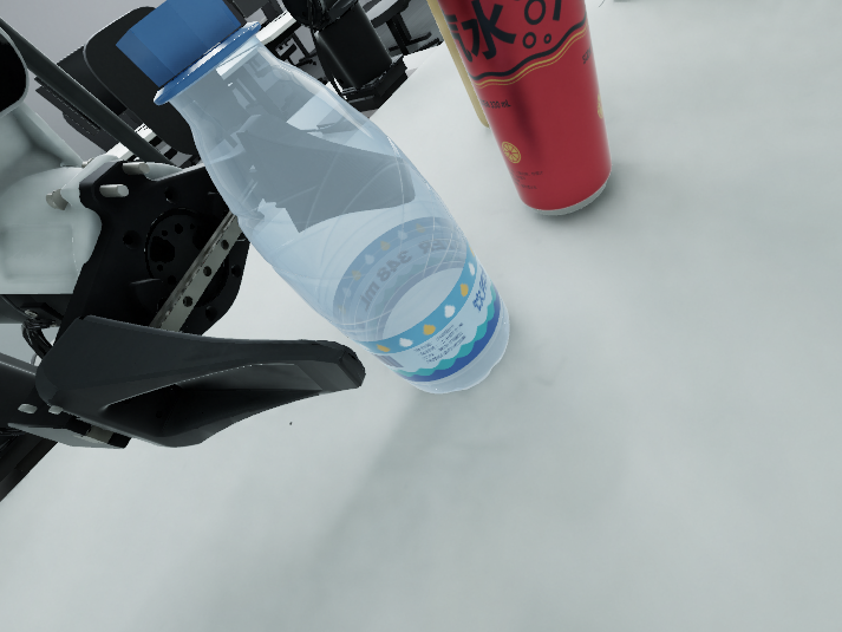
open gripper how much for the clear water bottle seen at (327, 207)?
2.0 inches
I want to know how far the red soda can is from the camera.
6.6 inches
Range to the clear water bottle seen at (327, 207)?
3.9 inches
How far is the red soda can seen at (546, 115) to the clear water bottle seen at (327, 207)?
4.6 inches
